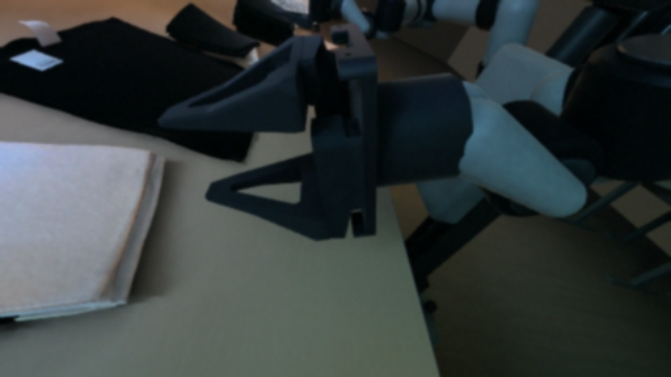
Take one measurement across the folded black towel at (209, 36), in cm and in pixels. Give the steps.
True span ≈ 16.7 cm
Opposite edges: (174, 16), (244, 57)
Span in the image = √((244 − 174)² + (57 − 16)²) = 81 px
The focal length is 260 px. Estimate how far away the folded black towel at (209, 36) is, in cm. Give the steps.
Depth = focal length × true span ÷ span in the image = 260 × 16.7 ÷ 81 = 53.6 cm
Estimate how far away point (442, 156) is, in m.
0.123
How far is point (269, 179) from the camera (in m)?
0.177
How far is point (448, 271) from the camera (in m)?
1.475
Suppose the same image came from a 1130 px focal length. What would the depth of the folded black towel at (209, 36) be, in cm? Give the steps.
Depth = focal length × true span ÷ span in the image = 1130 × 16.7 ÷ 81 = 233.0 cm
